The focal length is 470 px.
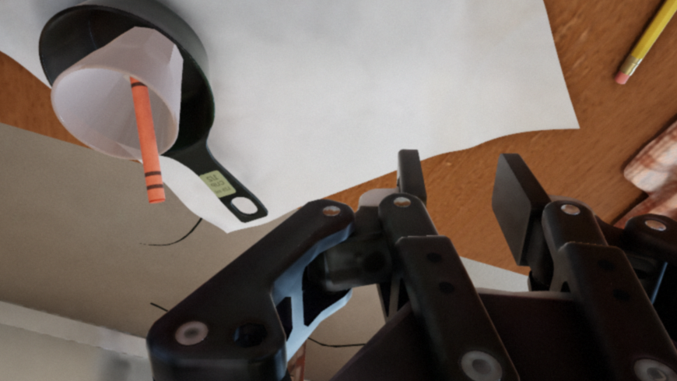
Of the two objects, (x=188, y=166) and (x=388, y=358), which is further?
(x=188, y=166)

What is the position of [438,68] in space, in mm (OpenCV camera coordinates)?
(59, -72, 275)

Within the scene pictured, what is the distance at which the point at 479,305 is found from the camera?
8.1cm

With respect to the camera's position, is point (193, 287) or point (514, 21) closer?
point (514, 21)

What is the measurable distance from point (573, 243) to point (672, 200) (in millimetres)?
307

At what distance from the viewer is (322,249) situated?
0.111m

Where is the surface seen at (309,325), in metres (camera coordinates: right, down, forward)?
(-0.007, 0.032, 0.114)

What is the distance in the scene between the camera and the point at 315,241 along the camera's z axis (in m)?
0.108

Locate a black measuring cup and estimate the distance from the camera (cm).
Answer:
[59, 54], 24.8 cm

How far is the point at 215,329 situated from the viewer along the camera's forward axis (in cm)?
8.2

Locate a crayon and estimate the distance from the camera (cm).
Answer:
[145, 128], 24.6 cm

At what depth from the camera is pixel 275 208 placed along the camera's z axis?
1.217ft

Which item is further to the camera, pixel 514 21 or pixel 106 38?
pixel 106 38

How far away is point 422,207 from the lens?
11.9cm

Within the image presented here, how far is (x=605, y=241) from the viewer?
106 millimetres

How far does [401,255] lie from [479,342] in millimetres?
27

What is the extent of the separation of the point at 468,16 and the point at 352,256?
0.182m

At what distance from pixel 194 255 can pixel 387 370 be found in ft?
5.970

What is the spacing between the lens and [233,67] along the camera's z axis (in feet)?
0.924
